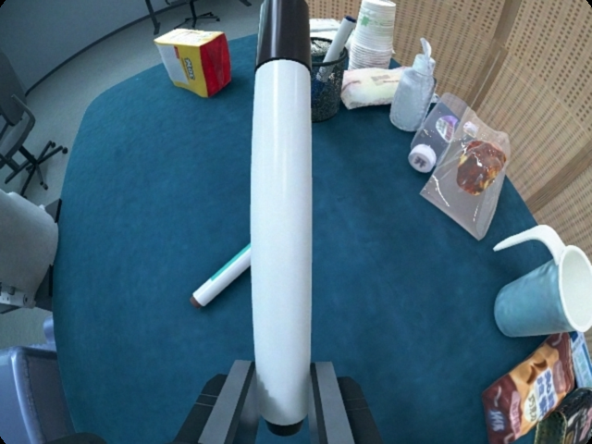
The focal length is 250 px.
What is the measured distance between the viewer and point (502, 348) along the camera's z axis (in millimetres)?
190

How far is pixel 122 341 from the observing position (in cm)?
21.0

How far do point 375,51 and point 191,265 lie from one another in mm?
407

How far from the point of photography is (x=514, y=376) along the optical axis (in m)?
0.151

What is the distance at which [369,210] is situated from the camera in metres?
0.271

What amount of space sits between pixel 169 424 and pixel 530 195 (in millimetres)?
1220

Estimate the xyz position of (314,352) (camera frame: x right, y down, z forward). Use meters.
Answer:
(0.017, 0.120, 0.209)

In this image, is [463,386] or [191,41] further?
[191,41]

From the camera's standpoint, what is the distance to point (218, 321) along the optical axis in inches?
8.79

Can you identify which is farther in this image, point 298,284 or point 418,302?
point 418,302

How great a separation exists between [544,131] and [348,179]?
2.955ft

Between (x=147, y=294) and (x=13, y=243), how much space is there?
22.8cm

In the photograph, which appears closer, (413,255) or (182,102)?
(413,255)

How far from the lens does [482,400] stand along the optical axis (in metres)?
0.167

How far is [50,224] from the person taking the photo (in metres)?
0.260

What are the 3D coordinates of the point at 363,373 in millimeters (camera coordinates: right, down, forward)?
(63, 139, 197)

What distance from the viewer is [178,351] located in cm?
20.9
